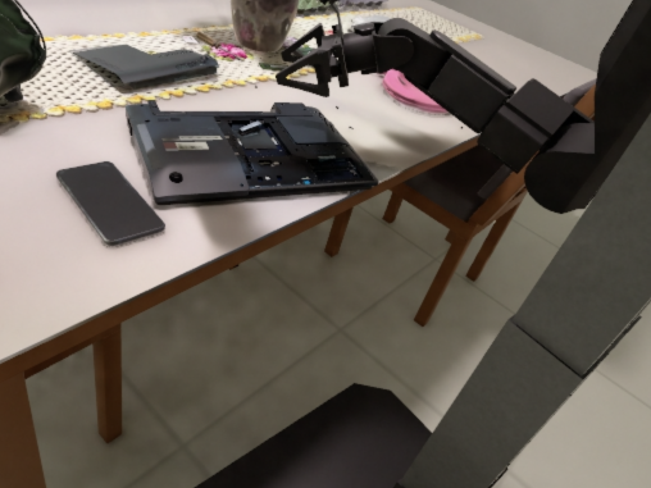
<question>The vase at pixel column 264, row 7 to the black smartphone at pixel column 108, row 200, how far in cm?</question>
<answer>65.5</answer>
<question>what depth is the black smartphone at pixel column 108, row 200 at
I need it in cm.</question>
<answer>65.6</answer>
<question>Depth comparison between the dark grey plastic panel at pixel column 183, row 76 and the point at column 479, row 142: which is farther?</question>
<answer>dark grey plastic panel at pixel column 183, row 76</answer>
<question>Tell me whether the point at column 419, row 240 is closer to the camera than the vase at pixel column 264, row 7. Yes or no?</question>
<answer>no</answer>
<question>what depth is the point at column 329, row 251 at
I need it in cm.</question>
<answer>190.4</answer>
